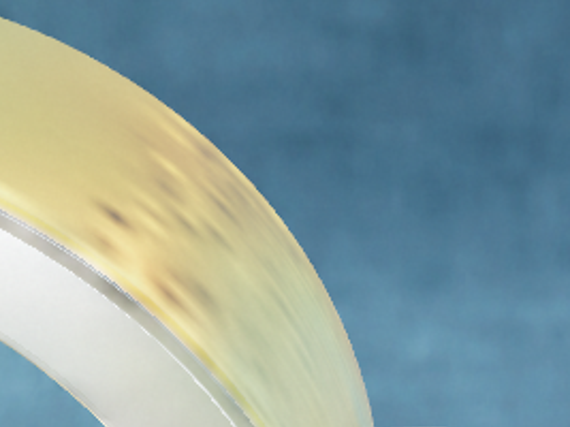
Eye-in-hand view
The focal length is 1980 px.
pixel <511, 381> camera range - 23.2cm.
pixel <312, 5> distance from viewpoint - 22.1cm.
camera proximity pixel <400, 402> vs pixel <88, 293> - Pixel <88, 293>.
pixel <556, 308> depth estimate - 23.0cm.
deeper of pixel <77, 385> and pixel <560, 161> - Pixel <560, 161>.
